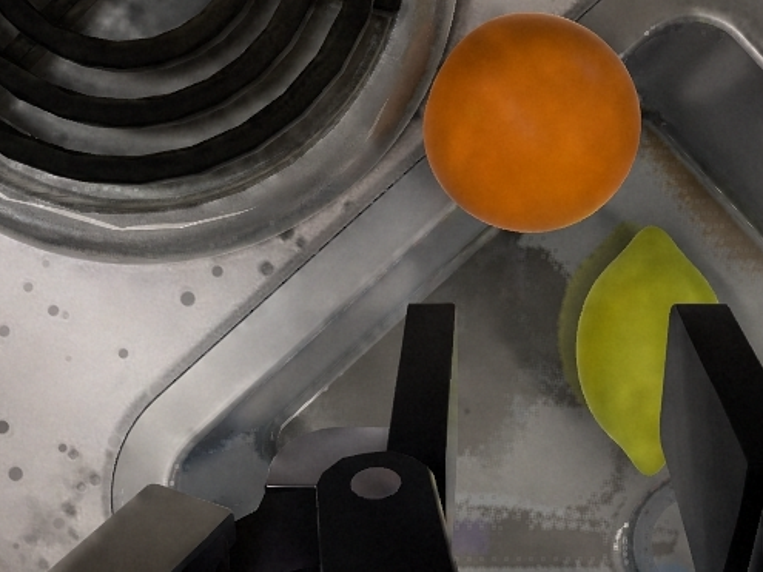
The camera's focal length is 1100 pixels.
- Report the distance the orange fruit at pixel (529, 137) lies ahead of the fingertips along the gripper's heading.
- About 56 millimetres, forward only.
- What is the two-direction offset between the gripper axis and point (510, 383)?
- Move the gripper 1 millimetre right and 84 millimetres down.
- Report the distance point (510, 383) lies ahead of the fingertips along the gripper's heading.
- About 131 millimetres, forward only.
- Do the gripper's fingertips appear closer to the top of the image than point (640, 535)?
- Yes.
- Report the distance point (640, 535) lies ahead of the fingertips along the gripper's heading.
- About 116 millimetres, forward only.
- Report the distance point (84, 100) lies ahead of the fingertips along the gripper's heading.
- About 81 millimetres, forward only.
